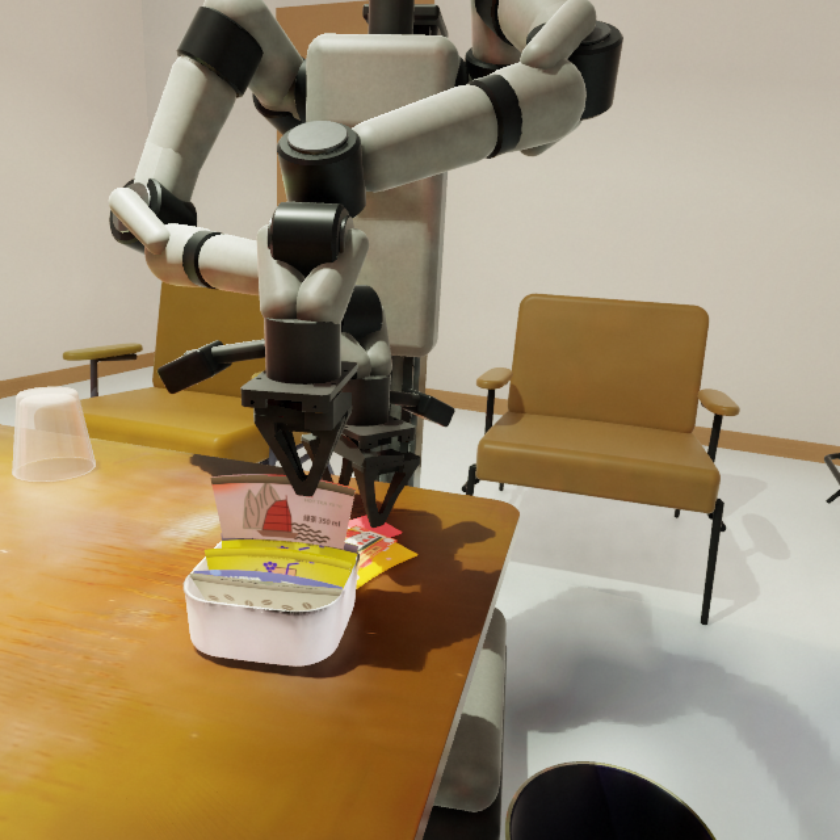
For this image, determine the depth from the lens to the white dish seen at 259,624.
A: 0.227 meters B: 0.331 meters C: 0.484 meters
C
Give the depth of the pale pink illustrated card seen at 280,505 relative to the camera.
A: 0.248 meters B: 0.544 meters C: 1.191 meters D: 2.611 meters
B
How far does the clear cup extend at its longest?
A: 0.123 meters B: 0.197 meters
A
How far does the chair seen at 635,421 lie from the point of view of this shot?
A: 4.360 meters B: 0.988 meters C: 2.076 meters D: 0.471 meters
C
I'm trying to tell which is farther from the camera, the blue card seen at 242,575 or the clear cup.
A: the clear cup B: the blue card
A
